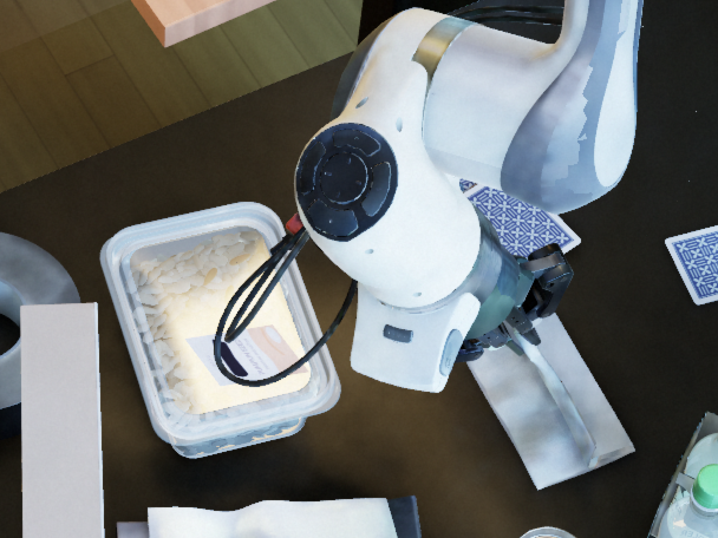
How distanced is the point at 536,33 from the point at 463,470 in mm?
412

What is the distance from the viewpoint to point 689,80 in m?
2.10

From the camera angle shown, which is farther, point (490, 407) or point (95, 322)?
point (490, 407)

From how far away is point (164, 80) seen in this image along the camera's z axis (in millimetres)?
2979

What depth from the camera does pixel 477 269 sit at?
1.68 m

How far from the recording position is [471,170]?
1.62 meters

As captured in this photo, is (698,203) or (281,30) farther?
(281,30)

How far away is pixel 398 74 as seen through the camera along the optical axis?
1.61 meters

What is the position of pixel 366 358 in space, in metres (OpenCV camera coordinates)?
(0.005, 0.058, 1.705)

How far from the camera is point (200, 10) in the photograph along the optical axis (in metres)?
2.13

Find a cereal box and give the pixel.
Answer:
[52, 414]

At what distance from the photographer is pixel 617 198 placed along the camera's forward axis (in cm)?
203.6

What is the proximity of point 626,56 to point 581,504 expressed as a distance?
413mm

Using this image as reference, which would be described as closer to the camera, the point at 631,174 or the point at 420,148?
the point at 420,148

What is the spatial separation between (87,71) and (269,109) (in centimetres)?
95.5

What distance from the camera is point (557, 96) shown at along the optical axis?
157.2 cm

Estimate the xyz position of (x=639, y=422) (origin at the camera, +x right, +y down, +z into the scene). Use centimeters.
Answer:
(20.7, 11.4, 192.6)

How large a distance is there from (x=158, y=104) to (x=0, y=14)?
0.22 meters
